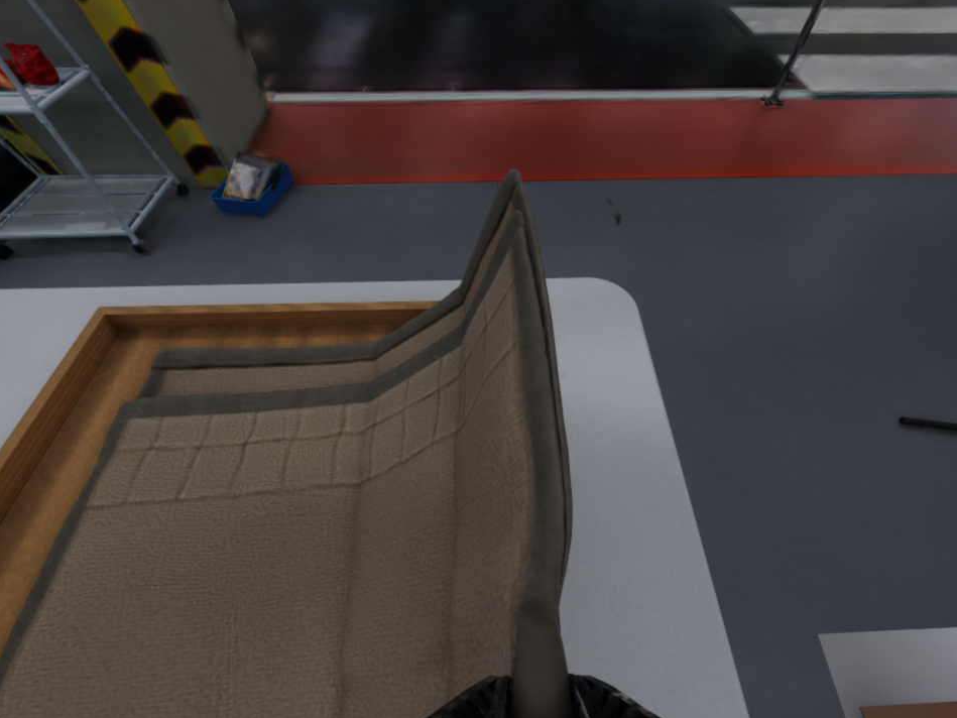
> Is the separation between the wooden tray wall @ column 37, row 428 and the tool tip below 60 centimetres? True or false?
True
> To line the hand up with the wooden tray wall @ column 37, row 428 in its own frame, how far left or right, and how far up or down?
30.4 centimetres to the left, 1.0 centimetres up
